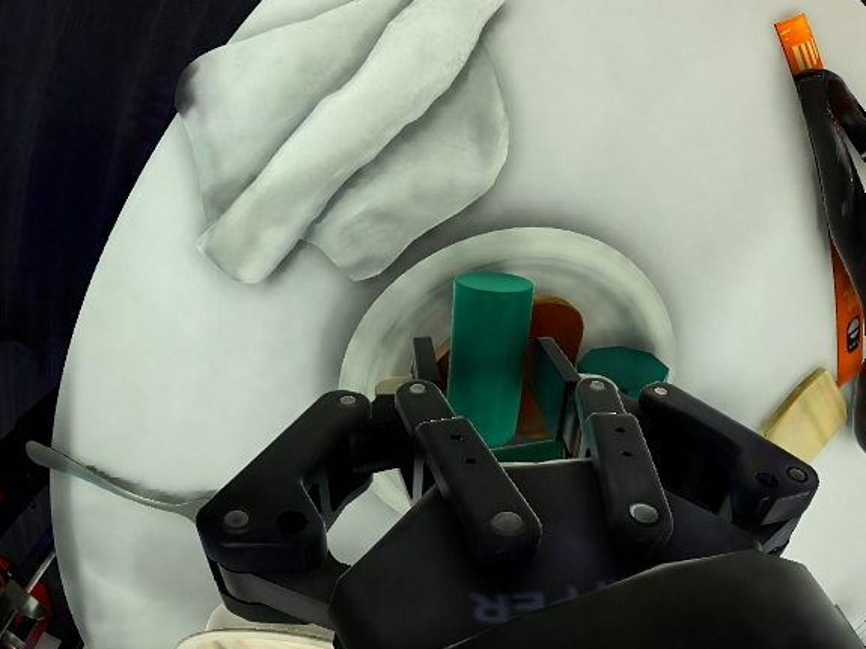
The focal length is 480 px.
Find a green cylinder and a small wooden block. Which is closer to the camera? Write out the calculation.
Green cylinder: pixel (472, 389), depth ~ 16.4 cm
Small wooden block: pixel (818, 393), depth ~ 20.1 cm
Depths: 16.4 < 20.1
Closer to the camera: green cylinder
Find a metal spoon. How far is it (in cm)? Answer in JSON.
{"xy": [47, 453], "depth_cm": 23.2}
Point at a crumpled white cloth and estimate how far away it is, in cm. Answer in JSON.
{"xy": [277, 112], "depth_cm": 16.4}
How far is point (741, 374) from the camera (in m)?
0.205
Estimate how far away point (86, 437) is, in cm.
22.9
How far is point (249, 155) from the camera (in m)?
0.171
